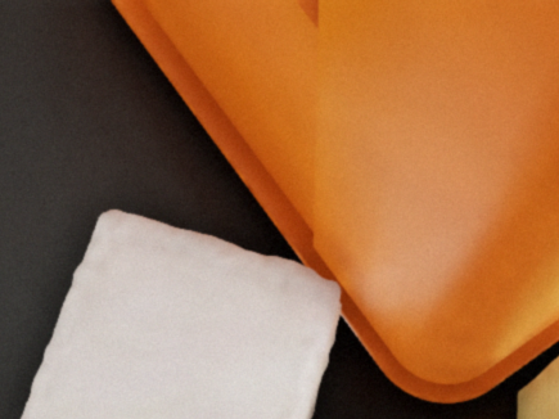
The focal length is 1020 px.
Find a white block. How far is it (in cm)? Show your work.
Pixel: (219, 374)
Opposite edges: (60, 314), (314, 411)
Size in pixels = √((314 - 60)² + (411 - 314)²) = 272 px
Real size ≈ 3.4 cm
Depth = focal length × real size / size in pixels = 1020 × 3.4 / 272 = 12.8 cm
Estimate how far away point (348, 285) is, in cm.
14.1
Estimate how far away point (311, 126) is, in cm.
11.1
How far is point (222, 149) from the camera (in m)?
0.151
